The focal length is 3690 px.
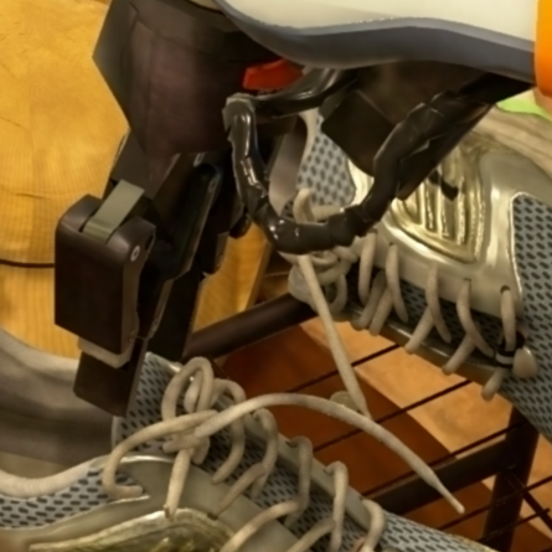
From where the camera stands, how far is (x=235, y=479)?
1.364m

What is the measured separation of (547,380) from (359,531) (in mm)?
122

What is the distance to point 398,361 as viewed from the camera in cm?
197.4

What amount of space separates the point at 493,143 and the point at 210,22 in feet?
1.075

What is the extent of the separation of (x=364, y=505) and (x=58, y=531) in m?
0.118

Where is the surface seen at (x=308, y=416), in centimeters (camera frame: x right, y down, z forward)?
(1.7, 7.4, 194.1)

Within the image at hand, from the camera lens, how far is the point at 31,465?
56.70 inches

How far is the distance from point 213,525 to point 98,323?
0.463 feet

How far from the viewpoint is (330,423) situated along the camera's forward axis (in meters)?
1.939

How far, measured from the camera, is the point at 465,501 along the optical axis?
6.273 feet

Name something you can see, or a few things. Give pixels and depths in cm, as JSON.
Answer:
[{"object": "grey blue sneaker", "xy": [185, 536], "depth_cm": 136.0}]

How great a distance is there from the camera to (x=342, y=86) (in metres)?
1.156

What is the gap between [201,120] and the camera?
1.218 m

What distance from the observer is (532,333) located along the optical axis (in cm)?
147.0

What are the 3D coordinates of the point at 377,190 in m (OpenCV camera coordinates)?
(0.030, -0.025, 1.073)
